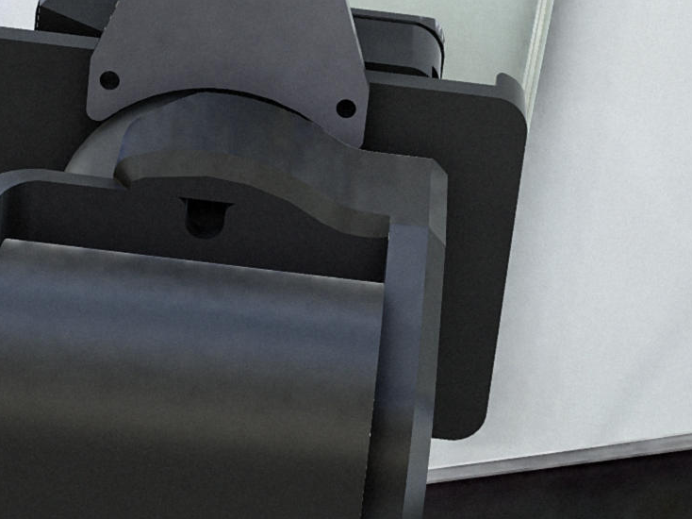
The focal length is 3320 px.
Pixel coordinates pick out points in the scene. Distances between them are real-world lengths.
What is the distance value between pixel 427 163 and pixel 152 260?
65 millimetres

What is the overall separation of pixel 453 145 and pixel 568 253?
6.23 inches

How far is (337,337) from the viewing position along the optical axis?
479mm

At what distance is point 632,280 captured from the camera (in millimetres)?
717

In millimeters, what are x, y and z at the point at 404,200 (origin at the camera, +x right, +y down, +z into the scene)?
(9, -9, 525)

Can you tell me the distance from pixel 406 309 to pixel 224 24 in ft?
0.252

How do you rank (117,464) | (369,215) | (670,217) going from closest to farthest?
(117,464)
(369,215)
(670,217)

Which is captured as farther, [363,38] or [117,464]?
[363,38]

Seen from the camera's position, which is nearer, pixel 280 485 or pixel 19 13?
pixel 280 485

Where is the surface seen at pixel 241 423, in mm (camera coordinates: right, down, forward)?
(-15, 23, 471)

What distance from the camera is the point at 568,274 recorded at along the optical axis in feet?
2.353

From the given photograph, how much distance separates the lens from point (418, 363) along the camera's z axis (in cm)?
49.0

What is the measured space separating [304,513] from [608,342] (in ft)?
0.823

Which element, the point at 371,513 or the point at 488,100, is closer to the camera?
the point at 371,513

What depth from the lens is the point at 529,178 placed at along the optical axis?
723 millimetres

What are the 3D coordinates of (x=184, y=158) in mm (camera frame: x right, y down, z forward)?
(-25, -16, 515)

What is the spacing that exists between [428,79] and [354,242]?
0.183 ft

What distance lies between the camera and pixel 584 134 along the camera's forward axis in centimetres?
72.6

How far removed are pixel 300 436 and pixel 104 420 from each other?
1.10 inches

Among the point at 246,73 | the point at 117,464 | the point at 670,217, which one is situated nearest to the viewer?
the point at 117,464

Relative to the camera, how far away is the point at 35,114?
56.5 centimetres

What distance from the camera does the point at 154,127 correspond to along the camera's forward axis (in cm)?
52.6

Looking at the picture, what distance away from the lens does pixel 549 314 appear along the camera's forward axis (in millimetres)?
714
